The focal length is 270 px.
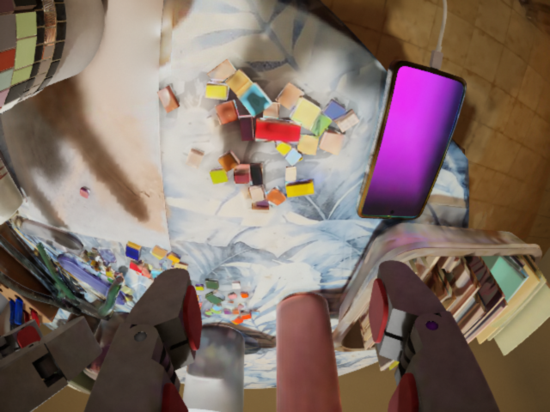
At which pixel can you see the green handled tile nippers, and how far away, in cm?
(95, 305), 37.8 cm

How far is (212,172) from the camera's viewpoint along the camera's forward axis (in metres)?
0.247

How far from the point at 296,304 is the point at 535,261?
397 millimetres

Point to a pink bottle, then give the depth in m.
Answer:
(296,369), 0.268 m

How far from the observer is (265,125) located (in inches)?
8.45

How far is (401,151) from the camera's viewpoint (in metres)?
0.229

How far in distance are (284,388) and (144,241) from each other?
0.246 metres

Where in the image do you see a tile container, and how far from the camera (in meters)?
(485, 244), 0.245 meters

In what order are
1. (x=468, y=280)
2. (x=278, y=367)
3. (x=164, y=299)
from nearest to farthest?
(x=164, y=299) → (x=468, y=280) → (x=278, y=367)

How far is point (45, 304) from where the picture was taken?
1.073ft

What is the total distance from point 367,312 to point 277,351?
0.128 meters

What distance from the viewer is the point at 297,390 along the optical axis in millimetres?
245

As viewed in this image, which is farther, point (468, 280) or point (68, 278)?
point (68, 278)

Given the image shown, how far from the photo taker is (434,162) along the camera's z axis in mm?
235

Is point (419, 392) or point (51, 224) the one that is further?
point (51, 224)

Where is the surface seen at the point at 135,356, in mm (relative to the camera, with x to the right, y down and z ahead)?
(-53, 58, 81)

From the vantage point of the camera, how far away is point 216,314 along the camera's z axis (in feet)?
1.301

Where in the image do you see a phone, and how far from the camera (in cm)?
(413, 89), 19.3 cm

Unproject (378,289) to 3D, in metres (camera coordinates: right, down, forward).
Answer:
(0.054, 0.044, 0.127)

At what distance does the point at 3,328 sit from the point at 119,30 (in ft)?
1.872

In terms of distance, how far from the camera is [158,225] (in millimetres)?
290
